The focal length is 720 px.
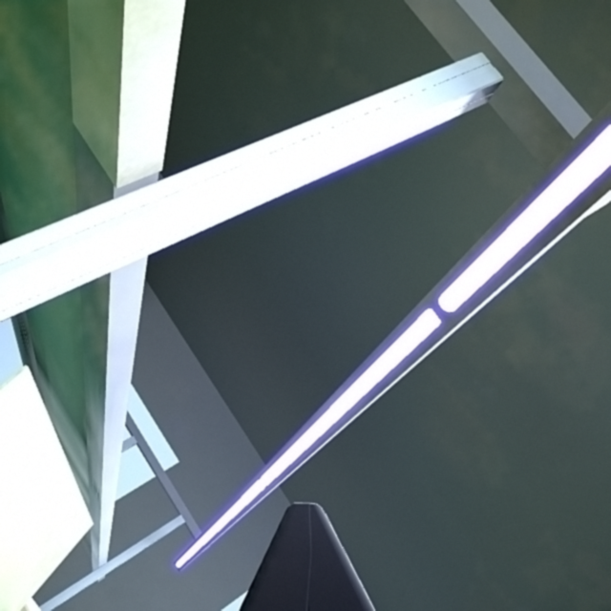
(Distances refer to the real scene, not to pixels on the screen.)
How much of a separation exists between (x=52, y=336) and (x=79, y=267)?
2.949 ft

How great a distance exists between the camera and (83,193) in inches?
25.84

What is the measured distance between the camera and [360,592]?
78 mm

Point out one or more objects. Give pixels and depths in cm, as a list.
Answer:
- white post (289, 166): 64.5 cm

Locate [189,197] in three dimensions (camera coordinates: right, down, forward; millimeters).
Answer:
(-97, -90, 603)

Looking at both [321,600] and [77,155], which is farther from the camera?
[77,155]

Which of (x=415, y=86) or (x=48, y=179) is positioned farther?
(x=48, y=179)

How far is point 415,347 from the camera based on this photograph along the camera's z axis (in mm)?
1097

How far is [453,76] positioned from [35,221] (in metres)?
0.608

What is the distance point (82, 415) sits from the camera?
5.110ft

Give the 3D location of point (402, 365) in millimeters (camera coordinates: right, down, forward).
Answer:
(154, 95, 1151)

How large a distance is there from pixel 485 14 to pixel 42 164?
1.715ft

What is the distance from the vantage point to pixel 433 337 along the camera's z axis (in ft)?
3.429

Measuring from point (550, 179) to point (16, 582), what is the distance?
0.790 meters

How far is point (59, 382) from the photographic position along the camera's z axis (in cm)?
162.1

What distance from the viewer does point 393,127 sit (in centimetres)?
70.3

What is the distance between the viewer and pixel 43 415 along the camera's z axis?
2.683ft

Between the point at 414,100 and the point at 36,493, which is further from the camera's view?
the point at 36,493
